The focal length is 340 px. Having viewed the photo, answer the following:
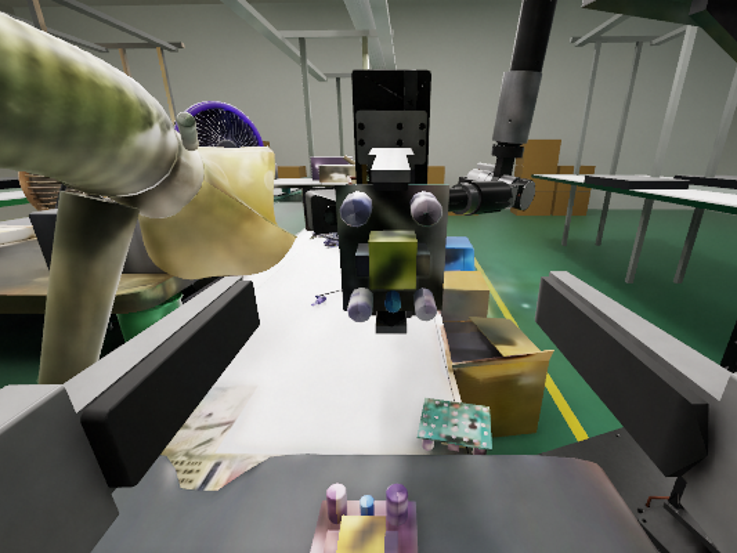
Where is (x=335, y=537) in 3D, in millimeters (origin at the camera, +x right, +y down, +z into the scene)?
(-11, 96, 125)

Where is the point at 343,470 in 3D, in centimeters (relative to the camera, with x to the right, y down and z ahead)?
(-1.1, 9.8, 17.1)

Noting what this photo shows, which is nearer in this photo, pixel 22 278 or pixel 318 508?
pixel 318 508

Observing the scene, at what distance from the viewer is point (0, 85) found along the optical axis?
15.5 cm

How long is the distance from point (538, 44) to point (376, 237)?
62.2cm

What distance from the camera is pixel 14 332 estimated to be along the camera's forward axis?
1.578ft

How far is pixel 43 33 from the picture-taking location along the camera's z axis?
17.9cm

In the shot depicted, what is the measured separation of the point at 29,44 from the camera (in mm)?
165

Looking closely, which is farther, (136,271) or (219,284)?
(136,271)

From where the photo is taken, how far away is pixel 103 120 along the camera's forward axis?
190mm

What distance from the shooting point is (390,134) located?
181 mm

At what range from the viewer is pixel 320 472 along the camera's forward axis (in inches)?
6.73

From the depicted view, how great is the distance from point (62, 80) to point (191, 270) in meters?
0.193

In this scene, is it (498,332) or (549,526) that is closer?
(549,526)

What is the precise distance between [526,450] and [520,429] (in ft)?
0.237

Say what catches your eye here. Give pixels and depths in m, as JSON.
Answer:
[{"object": "beige fume duct", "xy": [148, 170], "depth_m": 0.227}, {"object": "circuit board", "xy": [441, 423], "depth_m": 0.249}]

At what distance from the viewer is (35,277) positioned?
16.60 inches

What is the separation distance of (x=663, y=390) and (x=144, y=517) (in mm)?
201
